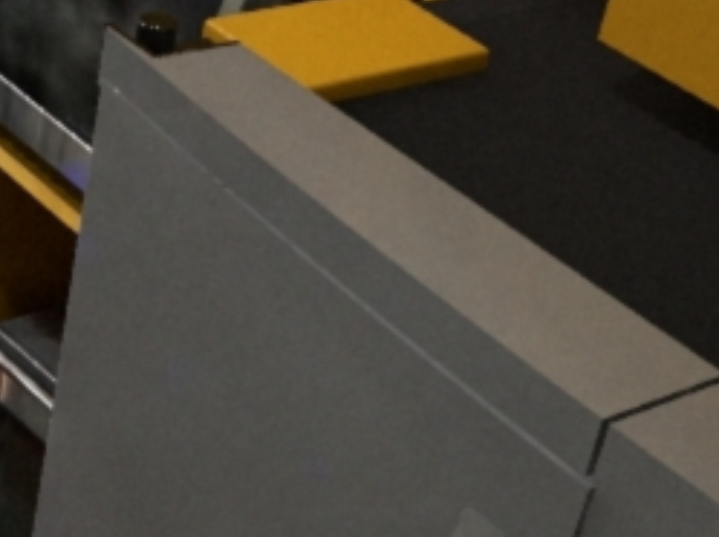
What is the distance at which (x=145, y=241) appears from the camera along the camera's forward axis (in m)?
1.182

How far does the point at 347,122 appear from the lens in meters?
1.139

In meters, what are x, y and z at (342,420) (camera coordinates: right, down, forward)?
(-0.009, 0.076, 1.067)

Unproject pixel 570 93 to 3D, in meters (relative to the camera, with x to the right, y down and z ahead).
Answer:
(0.126, -0.104, 1.286)

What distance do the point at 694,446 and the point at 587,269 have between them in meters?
0.187

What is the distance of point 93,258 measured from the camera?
123.2 centimetres

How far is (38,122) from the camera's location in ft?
5.948

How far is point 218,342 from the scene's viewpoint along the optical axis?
1141 millimetres

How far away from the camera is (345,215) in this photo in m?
1.049

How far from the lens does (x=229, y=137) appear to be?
1.104 m

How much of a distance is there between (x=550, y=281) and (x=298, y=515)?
0.191 metres

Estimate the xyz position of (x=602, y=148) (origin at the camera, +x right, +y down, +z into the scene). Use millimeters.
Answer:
(138, -68, 1228)

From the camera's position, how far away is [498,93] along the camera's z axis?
49.83 inches

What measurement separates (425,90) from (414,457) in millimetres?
295

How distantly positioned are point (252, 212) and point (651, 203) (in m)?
0.230

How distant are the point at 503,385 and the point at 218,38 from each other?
35.1 cm

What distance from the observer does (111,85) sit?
3.896 feet
